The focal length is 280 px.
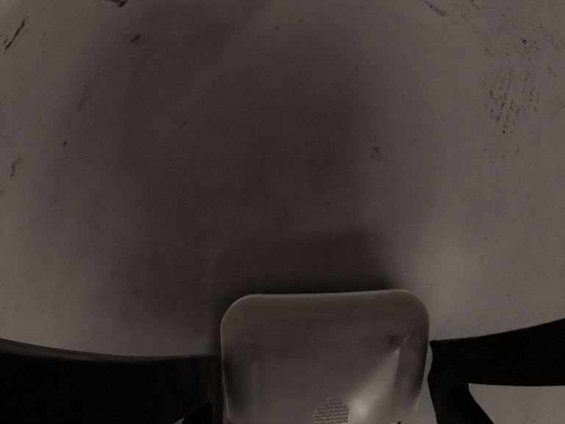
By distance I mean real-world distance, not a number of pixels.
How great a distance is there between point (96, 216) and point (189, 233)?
0.038 meters

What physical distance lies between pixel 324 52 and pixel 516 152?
0.086 meters

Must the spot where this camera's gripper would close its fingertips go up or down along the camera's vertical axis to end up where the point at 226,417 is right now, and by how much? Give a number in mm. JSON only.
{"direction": "down", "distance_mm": 30}

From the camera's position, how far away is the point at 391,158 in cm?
8.3

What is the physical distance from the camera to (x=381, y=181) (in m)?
0.082

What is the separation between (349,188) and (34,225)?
0.128m

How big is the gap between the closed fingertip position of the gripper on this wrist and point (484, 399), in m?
0.082

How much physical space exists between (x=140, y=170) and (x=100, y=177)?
0.018 metres

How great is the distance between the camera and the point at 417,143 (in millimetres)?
83

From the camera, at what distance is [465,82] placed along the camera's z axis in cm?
8.4

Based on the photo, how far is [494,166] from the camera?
8.2 centimetres

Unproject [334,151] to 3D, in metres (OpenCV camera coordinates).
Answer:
(0.016, -0.019, 0.083)

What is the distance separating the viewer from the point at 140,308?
81 mm

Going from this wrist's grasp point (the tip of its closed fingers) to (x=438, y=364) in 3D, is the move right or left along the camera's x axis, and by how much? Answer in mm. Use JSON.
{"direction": "right", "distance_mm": 27}

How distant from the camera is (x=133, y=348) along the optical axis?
80mm

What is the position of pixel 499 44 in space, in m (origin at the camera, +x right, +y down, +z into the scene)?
(0.103, -0.080, 0.086)

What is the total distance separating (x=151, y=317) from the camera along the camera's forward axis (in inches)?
3.19

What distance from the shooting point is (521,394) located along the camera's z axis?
0.073 metres

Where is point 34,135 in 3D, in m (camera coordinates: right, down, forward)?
(-0.115, -0.035, 0.088)

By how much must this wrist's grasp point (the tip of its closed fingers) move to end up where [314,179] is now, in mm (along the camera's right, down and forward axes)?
(-2, -52, 22)

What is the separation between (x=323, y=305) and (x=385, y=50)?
0.296ft

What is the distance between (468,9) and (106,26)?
6.88 inches
